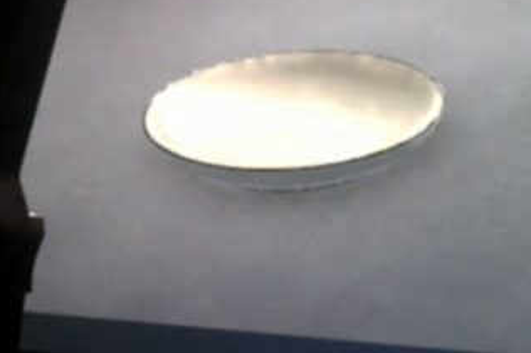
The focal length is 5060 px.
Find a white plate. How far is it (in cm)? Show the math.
Location: (306, 145)
Endpoints: (143, 121), (436, 121)
Size in the image = 436 - 143 = 293 px
Actual size ≈ 17.5 cm
Distance = focal length × actual size / size in the image = 5060 × 17.5 / 293 = 302.2 cm
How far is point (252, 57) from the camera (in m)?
3.078
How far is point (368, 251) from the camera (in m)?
2.883
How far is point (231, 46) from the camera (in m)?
3.178
